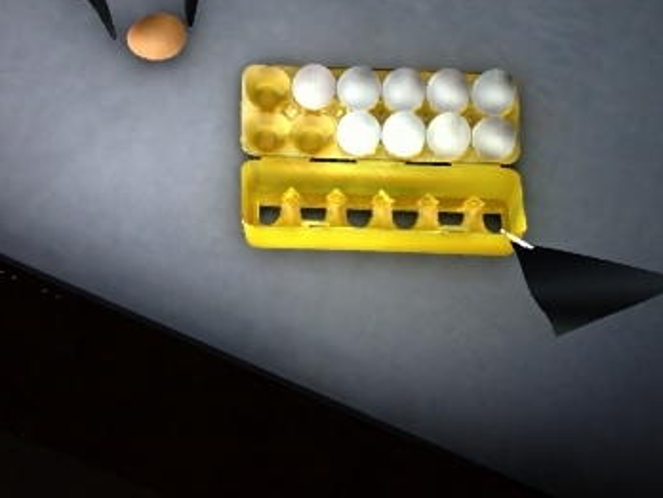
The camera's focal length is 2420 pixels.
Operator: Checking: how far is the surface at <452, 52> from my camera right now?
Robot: ~238 centimeters
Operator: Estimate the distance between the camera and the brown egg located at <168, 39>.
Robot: ~232 centimeters
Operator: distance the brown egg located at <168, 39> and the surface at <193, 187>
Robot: ~14 centimeters
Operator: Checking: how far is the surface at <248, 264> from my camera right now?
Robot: ~230 centimeters
